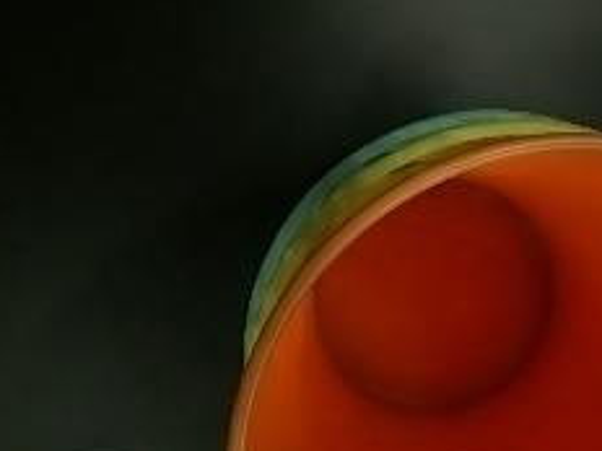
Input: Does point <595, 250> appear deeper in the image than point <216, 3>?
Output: no
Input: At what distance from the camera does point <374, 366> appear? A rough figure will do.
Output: 18 centimeters
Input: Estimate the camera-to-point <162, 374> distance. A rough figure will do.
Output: 22 centimeters
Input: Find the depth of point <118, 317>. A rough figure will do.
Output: 22 centimeters
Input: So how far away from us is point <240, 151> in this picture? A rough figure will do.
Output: 22 centimeters
